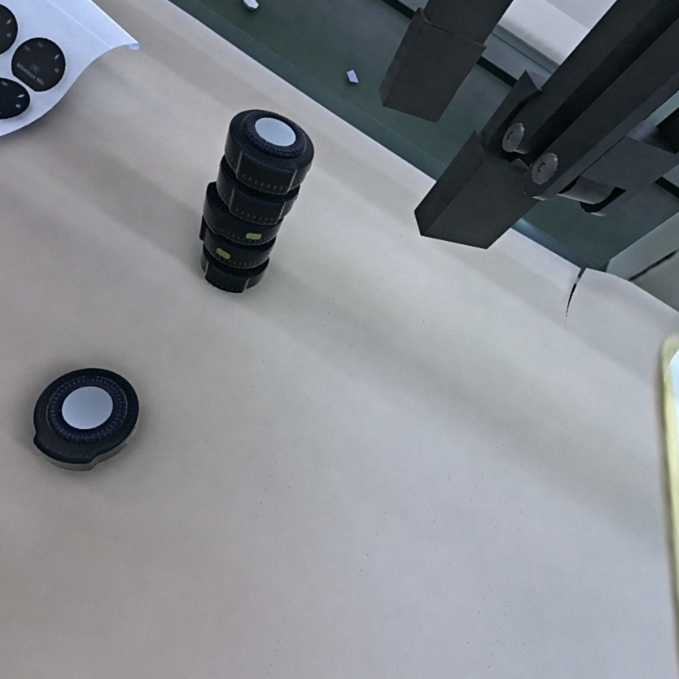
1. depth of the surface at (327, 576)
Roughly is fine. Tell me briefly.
Estimated at 0.15 m.
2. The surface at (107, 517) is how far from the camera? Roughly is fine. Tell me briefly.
0.13 m or so.
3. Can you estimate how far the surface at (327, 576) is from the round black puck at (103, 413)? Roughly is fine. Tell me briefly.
Estimated: 0.09 m.
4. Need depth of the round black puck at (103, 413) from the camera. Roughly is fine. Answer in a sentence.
The camera is 0.13 m from the round black puck at (103, 413).
